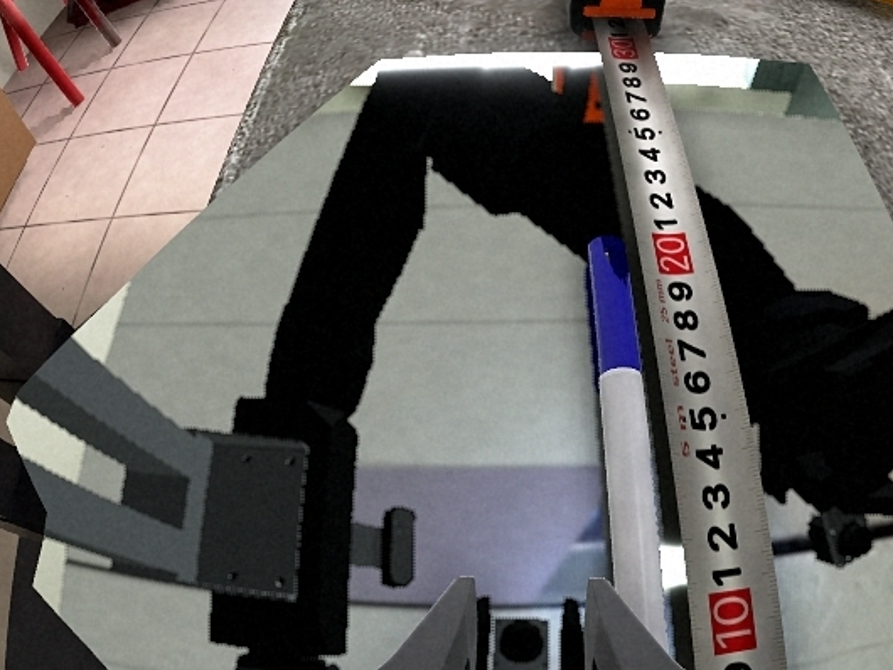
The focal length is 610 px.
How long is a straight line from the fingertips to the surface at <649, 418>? Roughly 59 millimetres.
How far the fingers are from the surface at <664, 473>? Roughly 51 millimetres.
